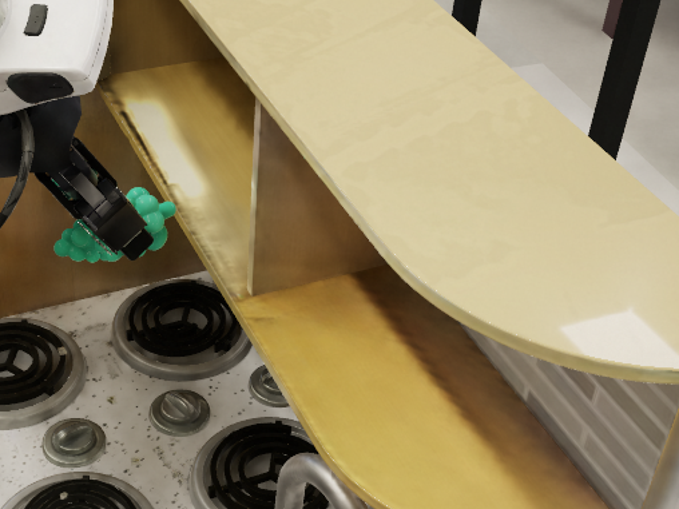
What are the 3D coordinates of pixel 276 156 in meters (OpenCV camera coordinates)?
(-0.039, -0.060, 0.718)

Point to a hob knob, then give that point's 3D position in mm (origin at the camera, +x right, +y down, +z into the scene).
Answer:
(79, 440), at (-219, 156, 976)

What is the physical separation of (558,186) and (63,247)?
1.116ft

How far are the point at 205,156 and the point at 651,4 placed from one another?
135.8 centimetres

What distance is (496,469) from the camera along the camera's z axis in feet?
2.23

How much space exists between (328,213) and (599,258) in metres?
0.25

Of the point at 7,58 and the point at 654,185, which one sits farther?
the point at 654,185

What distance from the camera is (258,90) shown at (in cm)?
65.5

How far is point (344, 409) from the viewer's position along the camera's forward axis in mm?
707

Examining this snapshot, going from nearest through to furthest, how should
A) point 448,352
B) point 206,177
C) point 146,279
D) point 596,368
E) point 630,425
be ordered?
1. point 596,368
2. point 630,425
3. point 448,352
4. point 206,177
5. point 146,279

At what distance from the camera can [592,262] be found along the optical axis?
1.814 ft

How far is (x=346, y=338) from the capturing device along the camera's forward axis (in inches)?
29.81

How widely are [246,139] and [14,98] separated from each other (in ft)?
1.11

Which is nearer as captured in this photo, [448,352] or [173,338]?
[448,352]

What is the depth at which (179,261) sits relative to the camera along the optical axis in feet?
3.80

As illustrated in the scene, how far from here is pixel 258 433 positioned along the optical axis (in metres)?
1.00

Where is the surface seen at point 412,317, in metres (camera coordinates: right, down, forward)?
(0.049, 0.042, 0.780)

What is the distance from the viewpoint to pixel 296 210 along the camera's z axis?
0.75 meters
